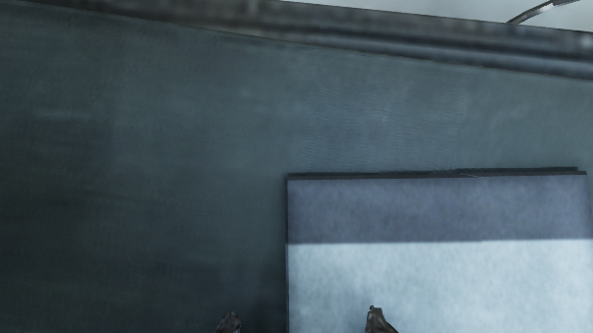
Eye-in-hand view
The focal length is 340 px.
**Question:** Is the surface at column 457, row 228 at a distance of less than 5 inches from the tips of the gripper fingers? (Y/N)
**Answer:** Y.

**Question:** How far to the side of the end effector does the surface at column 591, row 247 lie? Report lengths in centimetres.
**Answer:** 10.3 centimetres right.

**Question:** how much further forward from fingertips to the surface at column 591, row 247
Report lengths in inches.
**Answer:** 0.8 inches.

